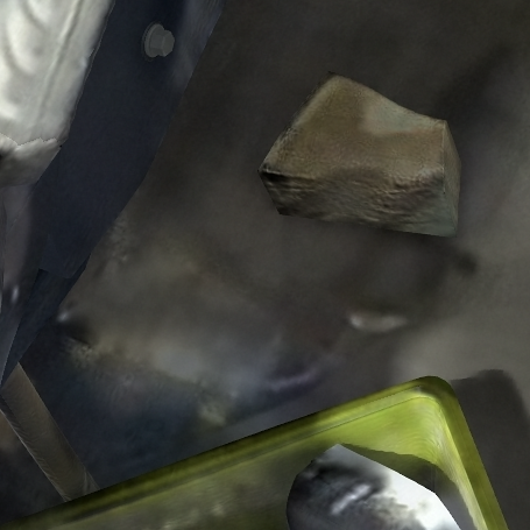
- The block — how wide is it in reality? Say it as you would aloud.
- one hundred thirty-seven millimetres
